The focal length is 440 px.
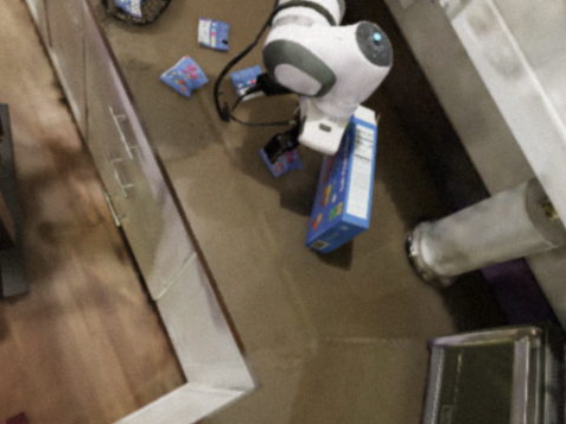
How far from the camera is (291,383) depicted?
80.4 centimetres

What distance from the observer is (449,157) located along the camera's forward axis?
1046 millimetres

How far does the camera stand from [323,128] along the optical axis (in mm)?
708

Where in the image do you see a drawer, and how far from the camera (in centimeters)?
(152, 273), 137.4 centimeters

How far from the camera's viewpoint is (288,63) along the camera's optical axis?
0.609 metres

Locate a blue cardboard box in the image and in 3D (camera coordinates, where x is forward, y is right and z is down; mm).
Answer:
[349, 220], at (757, 115, 14)

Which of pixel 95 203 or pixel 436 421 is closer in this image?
pixel 436 421

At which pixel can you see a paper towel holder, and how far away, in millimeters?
(449, 280), 991 millimeters

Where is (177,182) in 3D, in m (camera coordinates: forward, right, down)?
(0.845, -0.197, -0.056)

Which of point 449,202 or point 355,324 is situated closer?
point 355,324

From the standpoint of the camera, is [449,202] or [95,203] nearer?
[449,202]

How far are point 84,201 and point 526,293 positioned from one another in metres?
1.462

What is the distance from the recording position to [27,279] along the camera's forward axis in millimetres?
1463

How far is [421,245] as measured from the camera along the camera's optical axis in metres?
0.973

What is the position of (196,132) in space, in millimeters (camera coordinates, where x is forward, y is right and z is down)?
(893, -171, -158)

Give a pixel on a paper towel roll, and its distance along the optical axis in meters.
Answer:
[514, 232], 0.755 meters

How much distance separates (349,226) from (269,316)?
0.227m

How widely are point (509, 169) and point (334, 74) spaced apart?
0.533 metres

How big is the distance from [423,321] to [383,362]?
0.137 m

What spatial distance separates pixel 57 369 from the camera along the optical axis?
146.7cm

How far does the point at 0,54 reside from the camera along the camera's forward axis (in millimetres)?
1723
